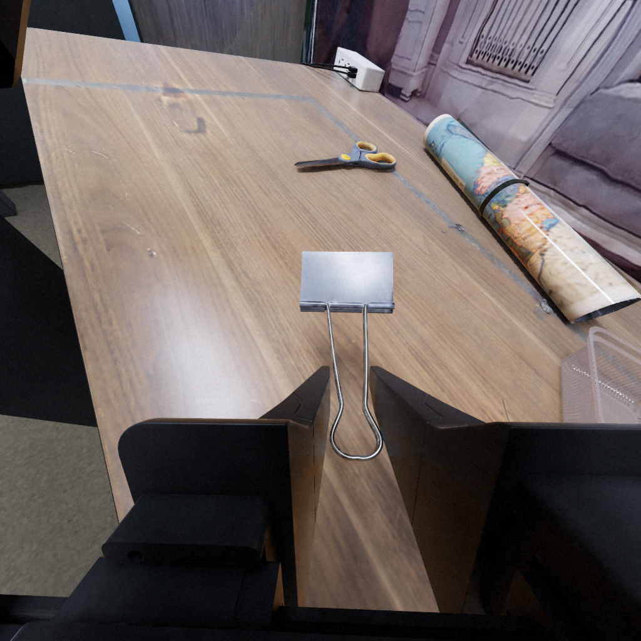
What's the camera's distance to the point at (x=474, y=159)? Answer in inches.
15.0
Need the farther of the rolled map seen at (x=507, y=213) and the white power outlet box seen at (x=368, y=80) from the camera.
white power outlet box
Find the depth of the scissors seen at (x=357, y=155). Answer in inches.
14.8
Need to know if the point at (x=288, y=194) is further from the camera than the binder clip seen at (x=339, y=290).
Yep.
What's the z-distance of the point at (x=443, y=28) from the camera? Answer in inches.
18.8
